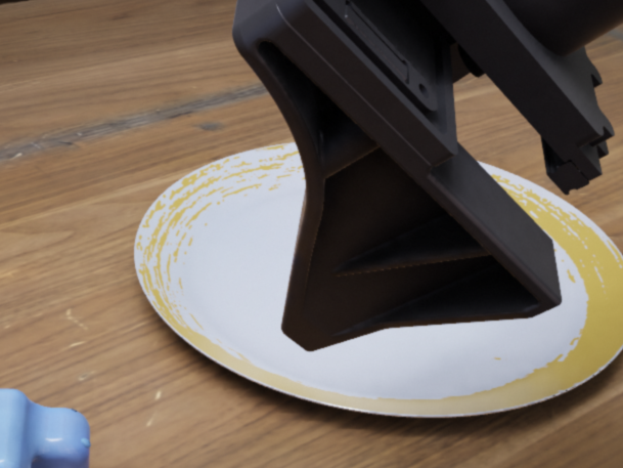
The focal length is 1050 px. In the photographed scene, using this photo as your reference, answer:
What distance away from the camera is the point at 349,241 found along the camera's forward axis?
0.836 feet

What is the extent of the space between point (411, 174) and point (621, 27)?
79.9 cm

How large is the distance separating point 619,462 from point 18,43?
55.3cm

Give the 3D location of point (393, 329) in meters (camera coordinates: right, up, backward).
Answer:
(0.040, -0.047, -0.519)

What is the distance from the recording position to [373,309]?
10.79 inches

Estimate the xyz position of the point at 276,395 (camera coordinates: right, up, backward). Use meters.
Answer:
(-0.016, -0.072, -0.473)

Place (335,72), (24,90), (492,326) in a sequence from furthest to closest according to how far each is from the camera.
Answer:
(24,90) > (492,326) > (335,72)

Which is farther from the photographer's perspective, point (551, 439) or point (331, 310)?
point (551, 439)

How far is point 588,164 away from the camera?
24.2cm

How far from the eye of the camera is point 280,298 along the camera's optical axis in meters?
0.534

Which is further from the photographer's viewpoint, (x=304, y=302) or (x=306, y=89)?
(x=304, y=302)

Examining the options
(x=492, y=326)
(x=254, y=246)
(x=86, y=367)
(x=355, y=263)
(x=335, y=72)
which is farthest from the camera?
(x=254, y=246)

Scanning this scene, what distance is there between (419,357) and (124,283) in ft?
0.511

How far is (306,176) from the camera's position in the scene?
0.224 m

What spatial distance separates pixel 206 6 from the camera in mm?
905

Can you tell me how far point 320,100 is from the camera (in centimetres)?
22.3

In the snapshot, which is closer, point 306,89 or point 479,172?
point 306,89

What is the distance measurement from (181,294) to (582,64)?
30.6 centimetres

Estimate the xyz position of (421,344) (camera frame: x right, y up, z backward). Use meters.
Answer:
(0.054, -0.054, -0.510)

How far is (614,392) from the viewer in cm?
49.4

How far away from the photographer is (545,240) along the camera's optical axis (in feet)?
0.818

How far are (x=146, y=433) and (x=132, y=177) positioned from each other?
227mm

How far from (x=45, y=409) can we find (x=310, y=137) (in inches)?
8.14
